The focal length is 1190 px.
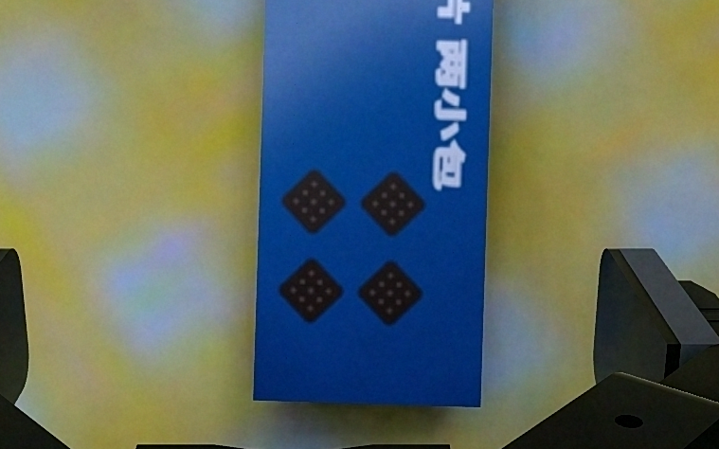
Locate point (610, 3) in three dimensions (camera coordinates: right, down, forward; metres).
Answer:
(0.061, -0.053, 0.288)

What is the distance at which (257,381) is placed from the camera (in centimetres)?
23.9

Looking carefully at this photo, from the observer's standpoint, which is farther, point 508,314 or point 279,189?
point 508,314

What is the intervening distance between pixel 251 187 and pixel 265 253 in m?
0.05

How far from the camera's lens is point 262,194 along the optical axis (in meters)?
0.24

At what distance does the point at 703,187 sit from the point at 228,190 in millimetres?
115

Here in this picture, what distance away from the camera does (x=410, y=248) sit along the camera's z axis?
24.0 cm

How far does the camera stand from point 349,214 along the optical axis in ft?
0.79

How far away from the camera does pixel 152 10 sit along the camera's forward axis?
0.29 metres

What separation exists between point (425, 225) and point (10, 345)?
0.10 m

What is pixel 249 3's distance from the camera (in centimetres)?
28.7

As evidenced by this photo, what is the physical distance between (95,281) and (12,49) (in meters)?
0.06

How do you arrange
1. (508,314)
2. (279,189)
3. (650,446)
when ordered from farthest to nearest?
(508,314) → (279,189) → (650,446)

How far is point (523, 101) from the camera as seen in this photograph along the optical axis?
288mm

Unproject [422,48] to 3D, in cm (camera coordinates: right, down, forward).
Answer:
(1.3, -3.5, 24.1)

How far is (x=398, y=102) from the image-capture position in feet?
0.79

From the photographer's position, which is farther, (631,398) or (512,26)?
(512,26)
